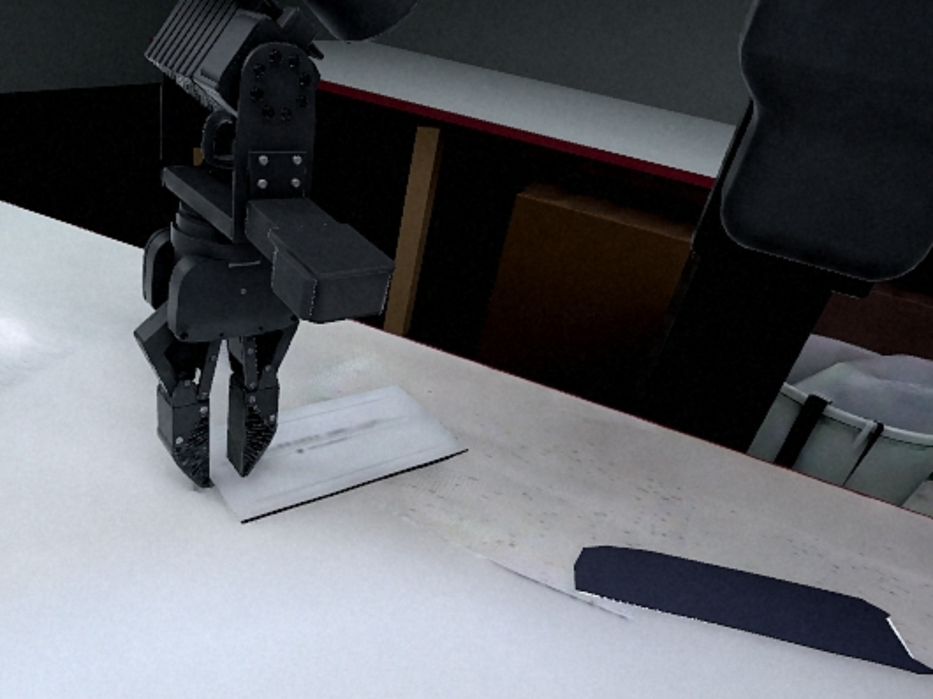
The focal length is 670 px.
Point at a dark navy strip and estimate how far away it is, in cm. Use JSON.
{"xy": [851, 620], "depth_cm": 45.2}
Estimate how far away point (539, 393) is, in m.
0.652
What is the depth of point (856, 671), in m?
0.418
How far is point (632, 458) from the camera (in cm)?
58.2
